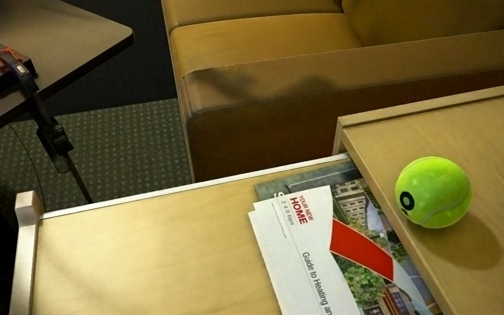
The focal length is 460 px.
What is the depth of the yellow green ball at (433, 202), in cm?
41.5
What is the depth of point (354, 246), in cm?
46.6
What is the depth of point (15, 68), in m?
0.551
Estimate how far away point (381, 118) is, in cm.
55.3
